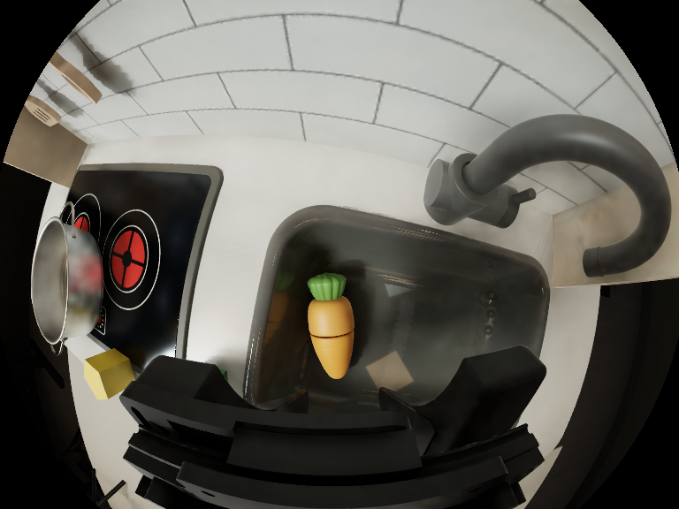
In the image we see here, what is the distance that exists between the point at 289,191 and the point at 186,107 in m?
0.113

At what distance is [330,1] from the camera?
2.29 inches

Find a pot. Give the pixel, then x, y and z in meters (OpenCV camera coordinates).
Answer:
[70, 268], at (-0.221, 0.011, 0.107)

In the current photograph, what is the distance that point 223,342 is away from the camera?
15.3 cm

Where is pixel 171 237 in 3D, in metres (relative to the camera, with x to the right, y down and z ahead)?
(-0.134, -0.014, 0.159)

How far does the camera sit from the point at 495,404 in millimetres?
37

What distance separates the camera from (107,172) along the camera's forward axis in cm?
16.9

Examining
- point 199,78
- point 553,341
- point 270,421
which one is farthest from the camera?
point 553,341

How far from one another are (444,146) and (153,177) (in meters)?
0.243

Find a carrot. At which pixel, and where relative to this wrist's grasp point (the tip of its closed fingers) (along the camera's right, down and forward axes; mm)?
(333, 349), offset (-7, -17, 38)

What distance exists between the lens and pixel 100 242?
158mm

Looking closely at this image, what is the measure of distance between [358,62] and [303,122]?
0.068 metres

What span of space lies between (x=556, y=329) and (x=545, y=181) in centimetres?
13.8

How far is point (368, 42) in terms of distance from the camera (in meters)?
0.078

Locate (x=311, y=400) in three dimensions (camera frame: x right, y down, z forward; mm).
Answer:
(-26, 134, 192)

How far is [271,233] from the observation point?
16.4cm

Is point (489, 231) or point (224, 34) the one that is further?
point (489, 231)

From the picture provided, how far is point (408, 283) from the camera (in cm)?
21.7

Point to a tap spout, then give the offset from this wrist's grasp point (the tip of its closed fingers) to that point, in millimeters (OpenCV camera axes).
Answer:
[561,129], offset (81, -138, -85)

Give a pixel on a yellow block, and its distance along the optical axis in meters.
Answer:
(103, 374), 0.109 meters

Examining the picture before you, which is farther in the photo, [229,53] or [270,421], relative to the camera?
[229,53]

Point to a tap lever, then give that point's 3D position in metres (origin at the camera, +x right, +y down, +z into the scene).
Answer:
(505,220), at (0.111, -0.023, 0.134)
